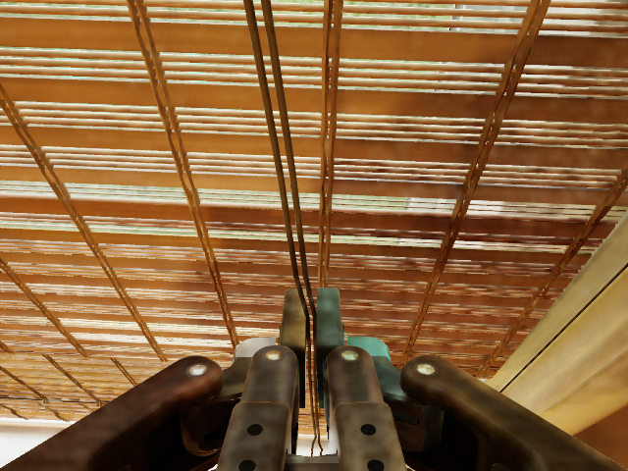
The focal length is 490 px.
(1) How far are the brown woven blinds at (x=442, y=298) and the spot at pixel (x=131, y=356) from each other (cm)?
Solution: 20
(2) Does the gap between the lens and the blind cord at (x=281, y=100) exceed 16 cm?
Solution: No.
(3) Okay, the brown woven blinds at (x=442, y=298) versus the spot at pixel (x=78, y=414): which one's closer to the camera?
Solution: brown woven blinds at (x=442, y=298)
